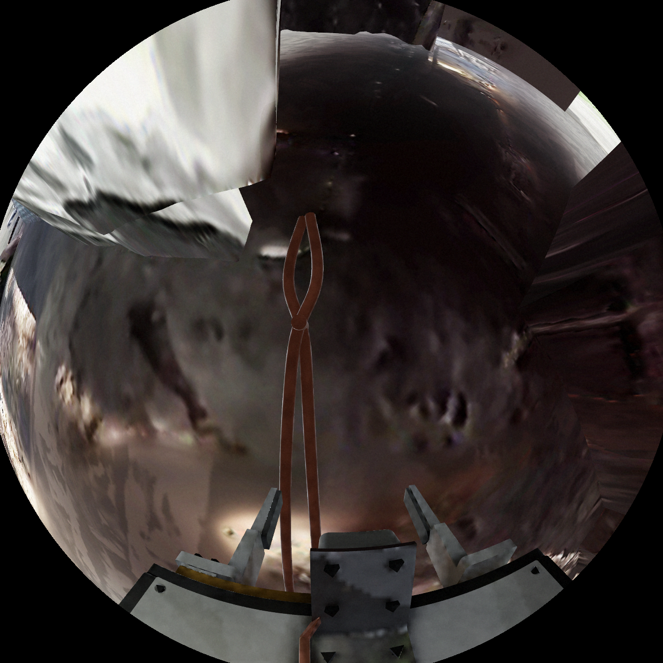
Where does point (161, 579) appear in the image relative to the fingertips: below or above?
Point (161, 579) appears below the fingertips in the image.
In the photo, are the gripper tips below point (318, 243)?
Yes.
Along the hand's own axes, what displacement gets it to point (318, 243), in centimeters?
It's 2.1 centimetres left, 19.8 centimetres up and 9.2 centimetres forward in the gripper's frame.
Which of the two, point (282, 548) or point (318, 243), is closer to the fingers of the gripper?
It would be point (282, 548).
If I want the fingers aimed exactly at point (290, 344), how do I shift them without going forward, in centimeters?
Shift 4.4 centimetres left and 10.0 centimetres up.
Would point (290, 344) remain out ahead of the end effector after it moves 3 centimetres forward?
Yes
